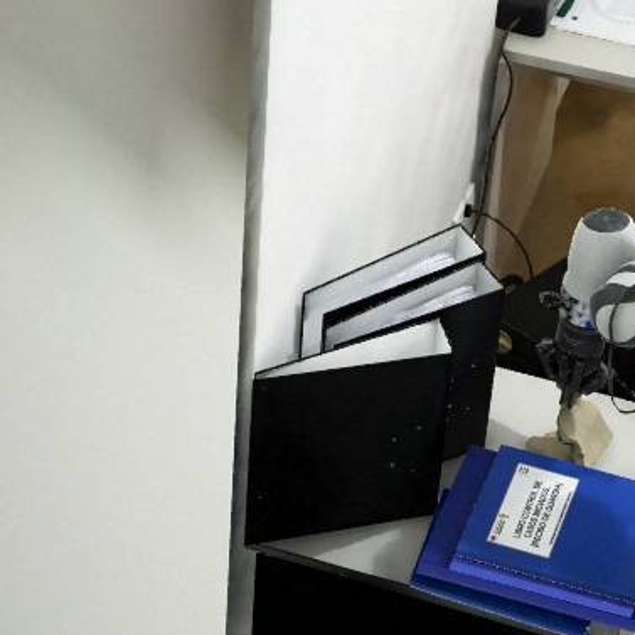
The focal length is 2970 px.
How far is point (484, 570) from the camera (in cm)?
432.9
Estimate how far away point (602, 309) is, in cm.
429.4
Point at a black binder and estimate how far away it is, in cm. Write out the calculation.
Pixel: (384, 415)
Edges: (249, 446), (447, 414)
Apparent size = sqrt((447 - 249)**2 + (446 - 414)**2) = 201 px
True size ~ 29.5 cm
Depth = focal length * true size / apparent size = 2970 * 29.5 / 201 = 435.9 cm
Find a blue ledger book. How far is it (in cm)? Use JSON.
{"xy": [538, 538], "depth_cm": 436.4}
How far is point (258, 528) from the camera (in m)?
4.40
